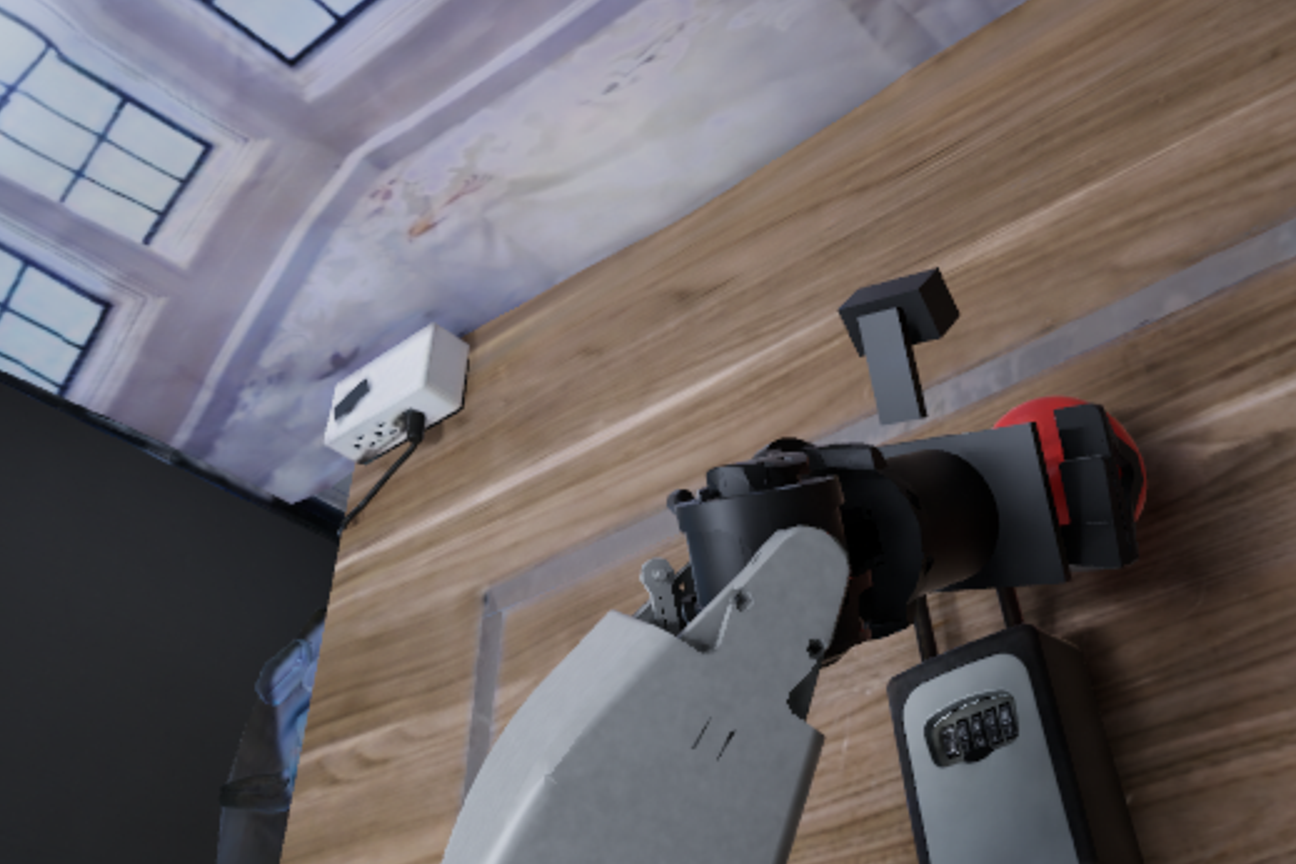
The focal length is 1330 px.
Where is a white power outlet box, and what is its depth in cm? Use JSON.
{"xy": [363, 435], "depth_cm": 117.6}
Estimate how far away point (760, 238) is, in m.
0.969
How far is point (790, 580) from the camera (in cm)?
43.8
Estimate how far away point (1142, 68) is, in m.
0.790
